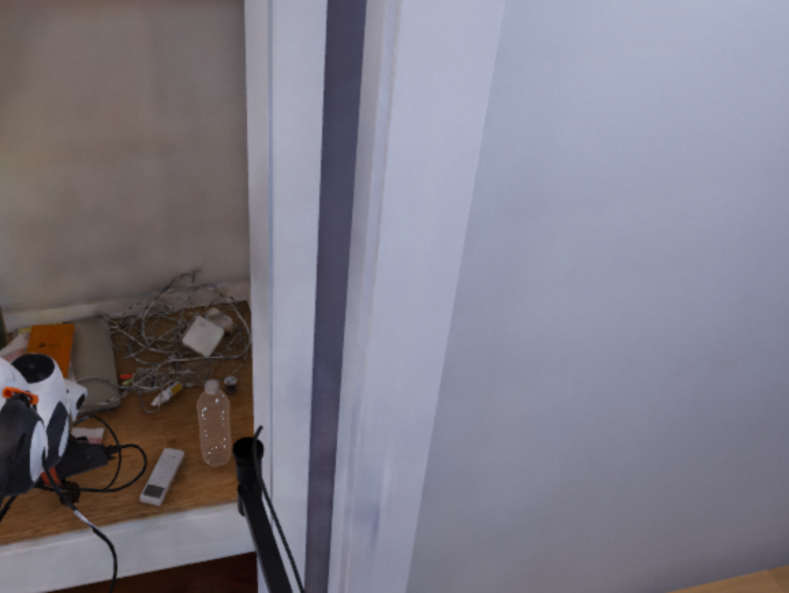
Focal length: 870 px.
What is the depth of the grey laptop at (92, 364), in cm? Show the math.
Actual size ≈ 8.6 cm
Opposite edges: (75, 368), (114, 361)
Size in the image = sqrt((114 - 75)^2 + (368 - 361)^2) = 40 px
Depth = focal length * actual size / size in the image = 870 * 8.6 / 40 = 187.1 cm
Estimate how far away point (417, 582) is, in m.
2.029
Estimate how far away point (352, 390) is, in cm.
129.4
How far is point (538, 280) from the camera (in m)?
1.510
